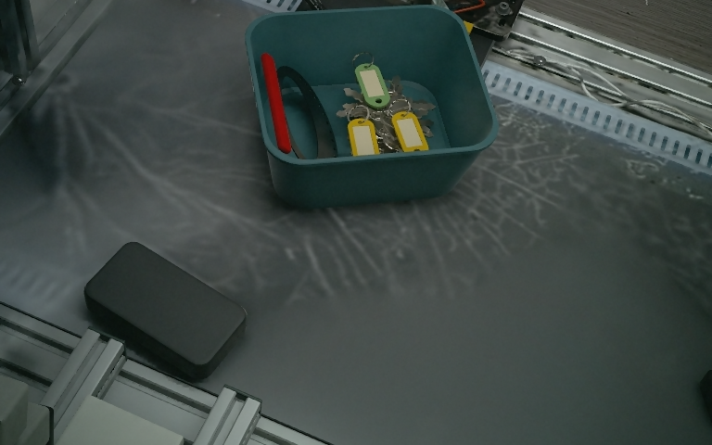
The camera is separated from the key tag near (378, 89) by 91.1 cm.
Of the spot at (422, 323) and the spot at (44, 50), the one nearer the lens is the spot at (422, 323).
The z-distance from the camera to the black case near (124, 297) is 79.6 cm.
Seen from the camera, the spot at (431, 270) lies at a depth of 87.4 cm.
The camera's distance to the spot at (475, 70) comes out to 89.4 cm.
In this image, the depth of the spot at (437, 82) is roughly 96.7 cm.
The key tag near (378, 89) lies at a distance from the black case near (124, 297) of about 28.1 cm.
